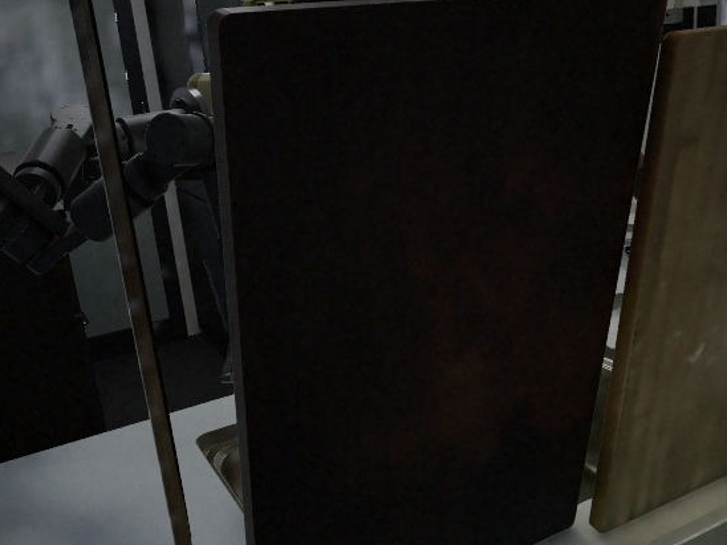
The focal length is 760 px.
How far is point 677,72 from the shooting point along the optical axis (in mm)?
544

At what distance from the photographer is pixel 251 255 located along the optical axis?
445 millimetres

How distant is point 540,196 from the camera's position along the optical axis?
0.55 m

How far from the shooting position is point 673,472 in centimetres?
75.0

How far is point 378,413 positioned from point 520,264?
150 mm

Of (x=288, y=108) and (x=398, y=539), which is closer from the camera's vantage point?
(x=288, y=108)

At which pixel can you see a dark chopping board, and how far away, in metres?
(348,203), 0.465 metres

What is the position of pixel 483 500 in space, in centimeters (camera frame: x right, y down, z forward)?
(10.3, 19.6, 65.6)

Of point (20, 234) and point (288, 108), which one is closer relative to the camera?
point (288, 108)

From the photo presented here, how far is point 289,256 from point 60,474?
629 mm

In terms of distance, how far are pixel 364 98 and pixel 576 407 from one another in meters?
0.37

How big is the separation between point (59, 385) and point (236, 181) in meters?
1.25

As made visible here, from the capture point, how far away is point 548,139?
0.53 m

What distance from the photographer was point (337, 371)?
0.52 metres

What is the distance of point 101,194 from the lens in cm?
92.3

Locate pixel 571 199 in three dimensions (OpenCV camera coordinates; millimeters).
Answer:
(152, -53, 562)

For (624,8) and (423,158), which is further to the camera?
(624,8)

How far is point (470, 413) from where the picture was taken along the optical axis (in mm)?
601
